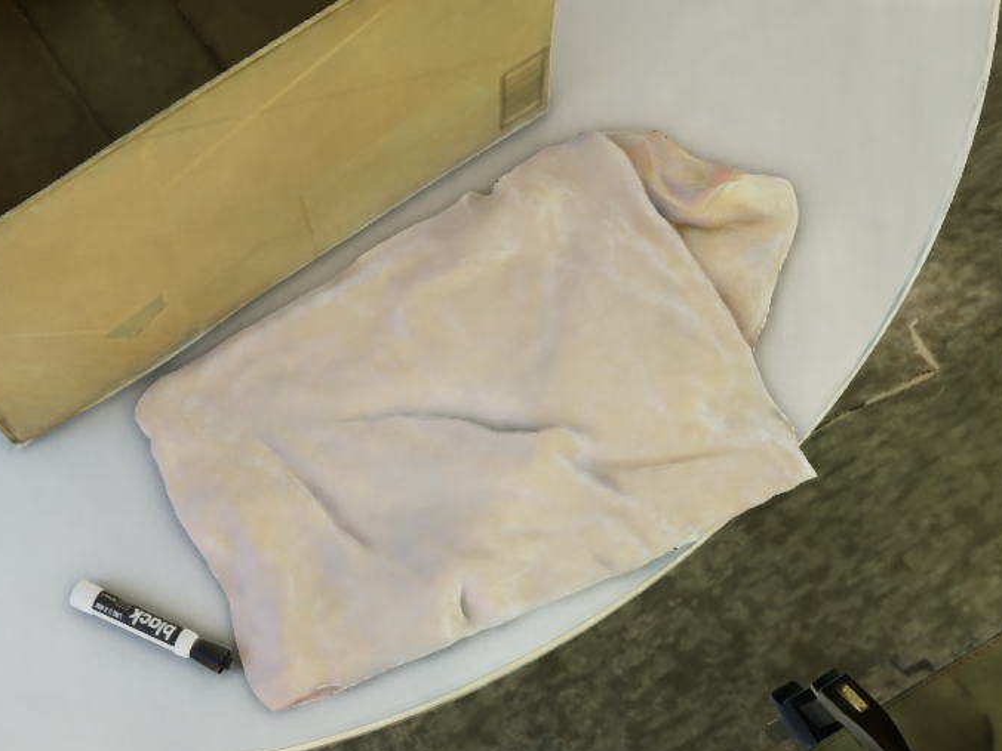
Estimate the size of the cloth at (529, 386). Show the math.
True span ≈ 44.5 cm
Edge pixels: (195, 545), (781, 268)
Apparent span = sqrt((781 - 195)^2 + (545 - 268)^2) = 648 px
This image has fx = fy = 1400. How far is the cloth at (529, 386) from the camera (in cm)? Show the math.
Depth = focal length * true span / apparent span = 1400 * 44.5 / 648 = 96.1 cm
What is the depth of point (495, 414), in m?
0.961
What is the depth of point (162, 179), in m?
0.817
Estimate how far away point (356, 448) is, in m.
0.962
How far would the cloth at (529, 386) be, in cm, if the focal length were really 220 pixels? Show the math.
Depth = focal length * true span / apparent span = 220 * 44.5 / 648 = 15.1 cm
